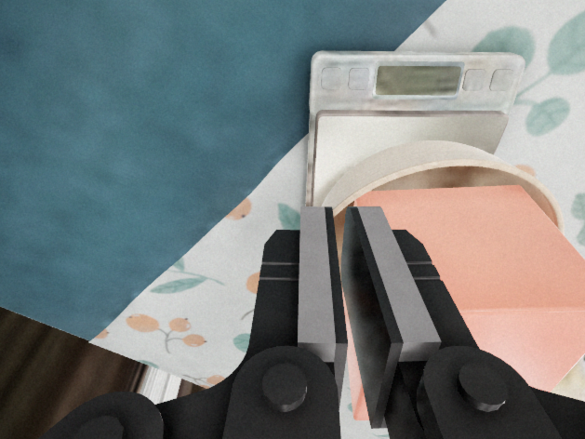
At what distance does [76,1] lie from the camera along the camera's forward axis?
0.169 m

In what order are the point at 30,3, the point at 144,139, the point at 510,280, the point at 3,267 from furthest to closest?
the point at 3,267 > the point at 144,139 > the point at 30,3 > the point at 510,280

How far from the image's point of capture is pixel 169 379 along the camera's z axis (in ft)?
1.831

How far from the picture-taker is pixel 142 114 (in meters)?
0.204

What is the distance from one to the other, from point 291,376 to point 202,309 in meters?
0.294

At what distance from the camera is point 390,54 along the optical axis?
0.571 feet

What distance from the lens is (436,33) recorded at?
17.6 centimetres

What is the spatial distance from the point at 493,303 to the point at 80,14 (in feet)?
0.699

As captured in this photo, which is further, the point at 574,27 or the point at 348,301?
the point at 574,27

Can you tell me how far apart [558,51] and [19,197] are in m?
0.329

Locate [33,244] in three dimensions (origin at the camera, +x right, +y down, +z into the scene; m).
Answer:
(-0.193, 0.018, 0.269)

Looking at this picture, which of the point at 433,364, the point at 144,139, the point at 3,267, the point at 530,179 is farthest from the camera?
the point at 3,267

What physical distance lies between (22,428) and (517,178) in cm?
60.6

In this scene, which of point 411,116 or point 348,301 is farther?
point 411,116

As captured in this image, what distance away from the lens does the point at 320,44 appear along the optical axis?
18.0 centimetres

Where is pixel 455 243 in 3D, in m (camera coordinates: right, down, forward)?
(0.059, 0.009, 0.130)

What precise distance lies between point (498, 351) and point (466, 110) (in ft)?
0.402

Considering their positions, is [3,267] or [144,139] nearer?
[144,139]

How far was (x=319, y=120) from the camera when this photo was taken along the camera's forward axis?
0.184 m

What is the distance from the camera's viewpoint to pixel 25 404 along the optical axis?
1.580 ft

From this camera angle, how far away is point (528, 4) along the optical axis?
168 mm

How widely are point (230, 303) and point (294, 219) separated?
11.0 centimetres

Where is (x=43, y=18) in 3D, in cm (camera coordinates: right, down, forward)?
(-12.0, -9.7, 17.4)
